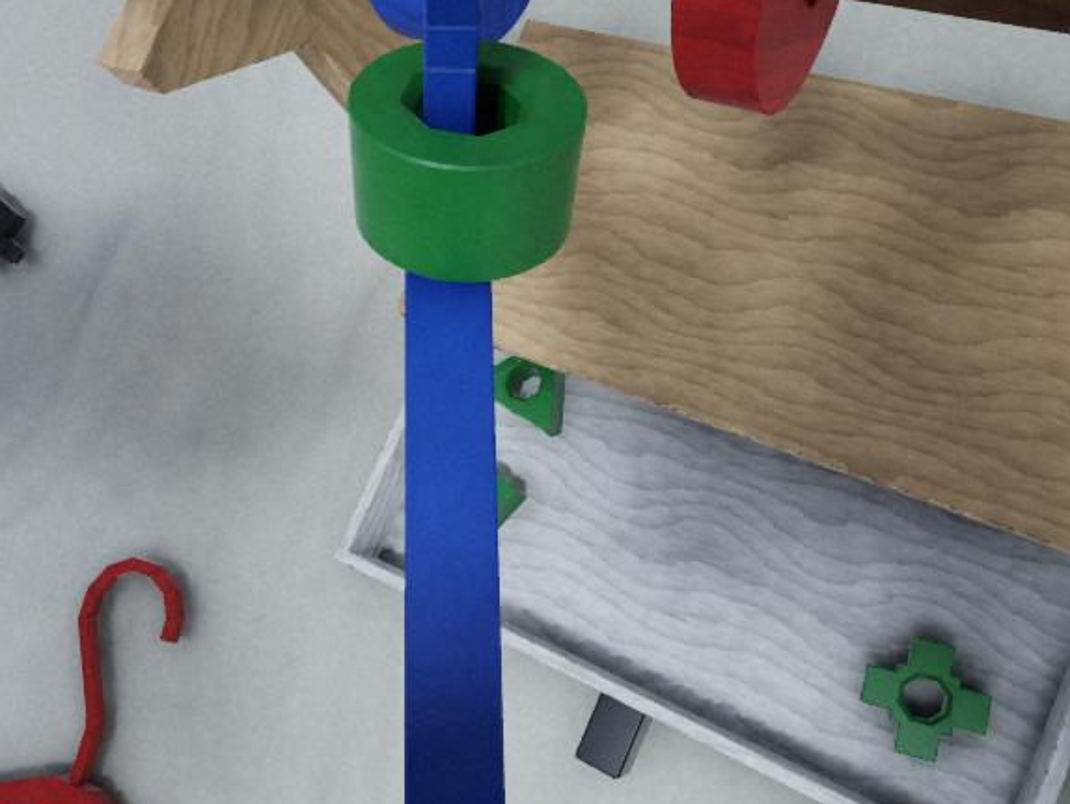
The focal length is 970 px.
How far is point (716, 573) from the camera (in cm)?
29.1
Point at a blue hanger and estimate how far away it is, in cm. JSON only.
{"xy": [465, 510], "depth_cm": 9.4}
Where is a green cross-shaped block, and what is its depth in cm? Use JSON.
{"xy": [931, 663], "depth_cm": 25.3}
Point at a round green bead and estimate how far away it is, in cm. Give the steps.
Pixel: (478, 221)
Edges: (350, 160), (581, 160)
Size in the image = 581 - 350 = 231 px
Physical size ≈ 2.3 cm
Distance from the camera = focal length × physical size / size in the image = 970 × 2.3 / 231 = 9.7 cm
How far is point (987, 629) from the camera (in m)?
0.26
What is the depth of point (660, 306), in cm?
28.8
